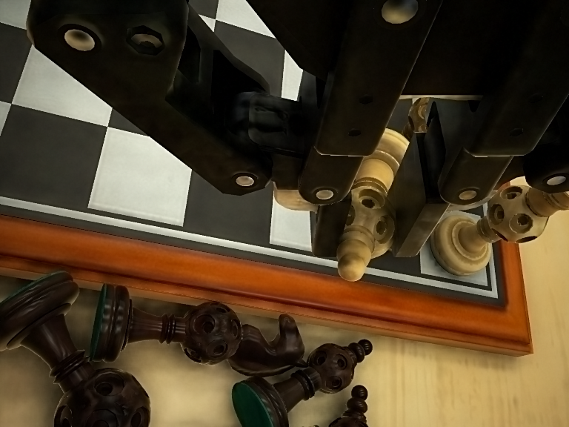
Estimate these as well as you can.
In camera coordinates, the dark knight @ (202, 340) has a depth of 21 centimeters.
Along the camera's viewing axis, the point at (271, 294) is 24 centimeters out.
Of the point at (120, 418) and the light rook @ (507, 220), the camera is farther from the light rook @ (507, 220).
Along the camera's viewing axis, the point at (175, 198) is 24 centimeters out.
In this image, the depth of the point at (523, 426) is roughly 27 centimeters.
The 3D distance between the light rook @ (507, 220) and the dark knight @ (202, 340) comes to 14 centimeters.
